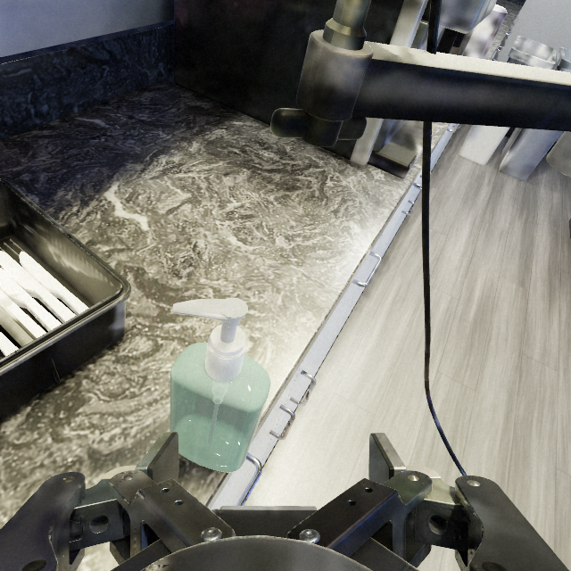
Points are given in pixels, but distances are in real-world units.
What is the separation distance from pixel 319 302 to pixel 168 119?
50.8 centimetres

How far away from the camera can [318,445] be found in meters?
1.285

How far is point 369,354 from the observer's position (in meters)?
1.570

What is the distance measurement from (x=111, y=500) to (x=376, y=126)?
2.473ft

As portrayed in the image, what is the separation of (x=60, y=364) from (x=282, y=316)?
251mm

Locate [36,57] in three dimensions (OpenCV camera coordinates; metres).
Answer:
(-0.387, -0.354, 0.646)

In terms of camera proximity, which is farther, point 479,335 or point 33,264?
point 479,335

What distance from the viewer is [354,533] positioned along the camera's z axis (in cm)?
10.3

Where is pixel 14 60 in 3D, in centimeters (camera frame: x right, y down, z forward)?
(-40.4, -33.6, 62.1)

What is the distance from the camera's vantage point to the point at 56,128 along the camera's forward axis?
2.335ft

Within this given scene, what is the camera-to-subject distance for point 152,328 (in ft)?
1.560

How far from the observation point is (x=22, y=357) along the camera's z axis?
1.112ft

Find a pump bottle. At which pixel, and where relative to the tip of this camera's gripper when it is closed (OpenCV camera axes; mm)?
(215, 413), offset (-46, 17, 101)

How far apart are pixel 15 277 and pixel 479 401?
1.530 m

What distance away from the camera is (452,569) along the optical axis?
3.687 feet

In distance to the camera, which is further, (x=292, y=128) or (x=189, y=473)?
(x=189, y=473)

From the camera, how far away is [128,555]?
0.132m

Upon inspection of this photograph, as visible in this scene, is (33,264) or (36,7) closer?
(33,264)
